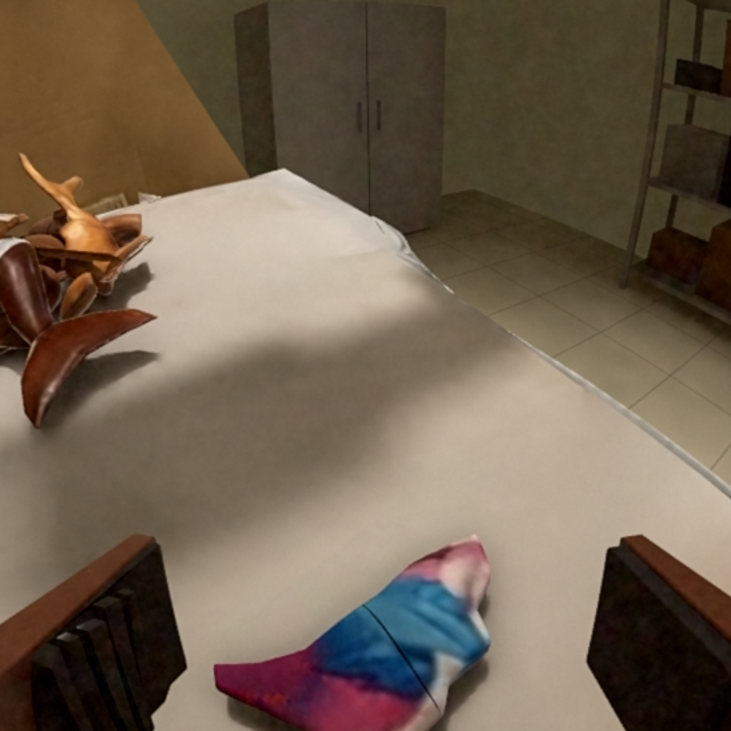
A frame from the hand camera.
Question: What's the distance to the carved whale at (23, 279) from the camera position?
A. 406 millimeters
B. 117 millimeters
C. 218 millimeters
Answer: C

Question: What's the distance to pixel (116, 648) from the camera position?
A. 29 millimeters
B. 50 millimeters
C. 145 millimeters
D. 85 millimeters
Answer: B

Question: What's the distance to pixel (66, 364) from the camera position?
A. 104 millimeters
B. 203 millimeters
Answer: B

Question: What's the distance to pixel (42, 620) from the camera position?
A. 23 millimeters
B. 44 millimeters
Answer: B

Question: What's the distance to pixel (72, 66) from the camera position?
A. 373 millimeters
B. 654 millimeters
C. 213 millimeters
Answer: A

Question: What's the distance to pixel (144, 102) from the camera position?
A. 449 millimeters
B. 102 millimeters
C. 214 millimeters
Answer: A

